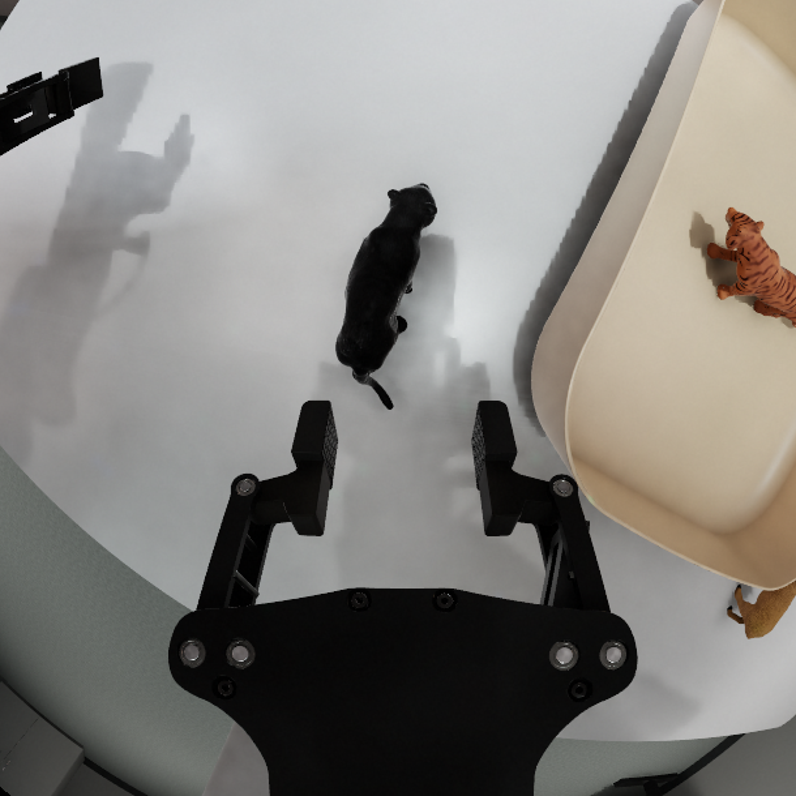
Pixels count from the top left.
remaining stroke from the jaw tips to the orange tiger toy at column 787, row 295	6.4 cm
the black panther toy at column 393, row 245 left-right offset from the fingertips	left: 0.5 cm
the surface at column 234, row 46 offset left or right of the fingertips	left: 10.8 cm
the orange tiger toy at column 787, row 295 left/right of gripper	right
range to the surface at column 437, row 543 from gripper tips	14.9 cm
